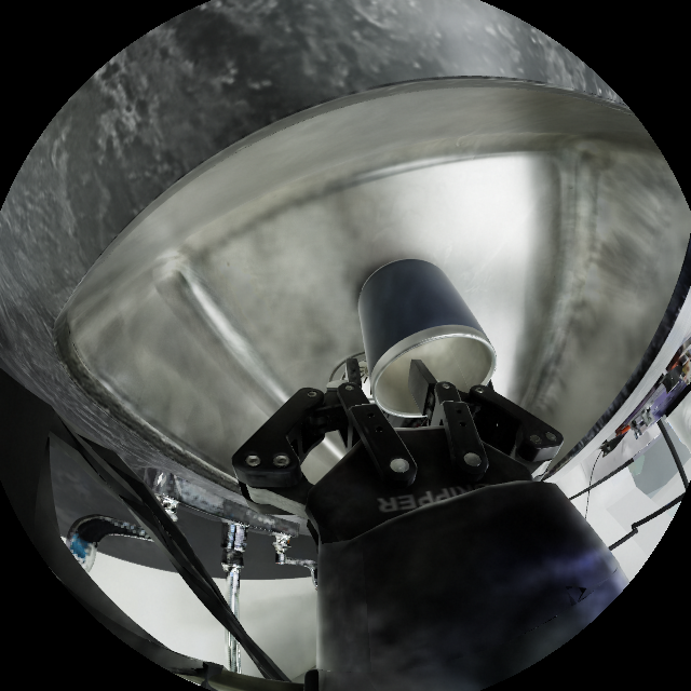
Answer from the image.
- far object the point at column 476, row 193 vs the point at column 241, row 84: the point at column 476, row 193
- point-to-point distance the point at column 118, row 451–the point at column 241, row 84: 25.7 cm
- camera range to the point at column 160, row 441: 13.6 cm
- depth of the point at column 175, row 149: 3.4 cm
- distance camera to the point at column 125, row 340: 13.0 cm
